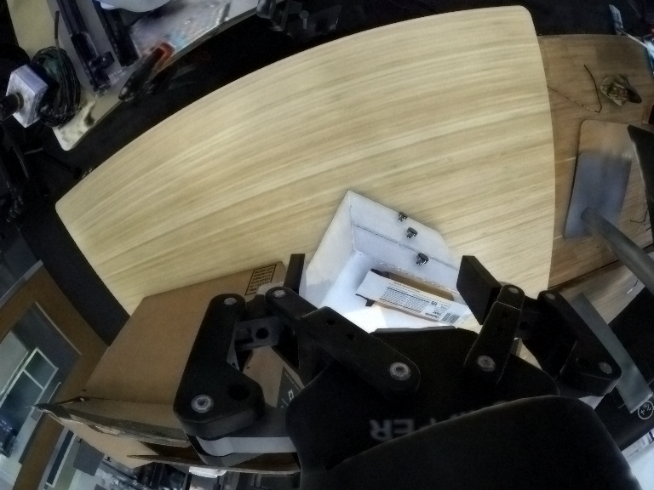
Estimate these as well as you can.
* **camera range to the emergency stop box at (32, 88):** 24.8 centimeters.
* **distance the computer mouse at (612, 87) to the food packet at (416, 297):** 60.0 centimeters.
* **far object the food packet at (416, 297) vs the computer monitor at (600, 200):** The computer monitor.
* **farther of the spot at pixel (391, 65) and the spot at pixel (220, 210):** The spot at pixel (220, 210).
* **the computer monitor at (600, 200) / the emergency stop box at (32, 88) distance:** 111.7 centimeters.
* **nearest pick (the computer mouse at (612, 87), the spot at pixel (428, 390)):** The spot at pixel (428, 390).
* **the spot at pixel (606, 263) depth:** 58.4 centimeters.
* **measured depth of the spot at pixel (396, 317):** 32.7 centimeters.
